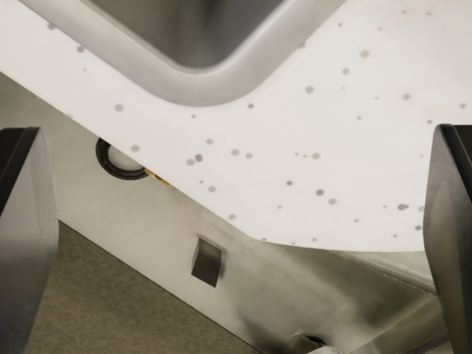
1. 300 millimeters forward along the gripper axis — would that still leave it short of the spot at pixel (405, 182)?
No.
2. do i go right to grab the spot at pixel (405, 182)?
Yes.
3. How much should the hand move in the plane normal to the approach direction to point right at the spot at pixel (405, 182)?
59 millimeters right / 102 millimeters down.
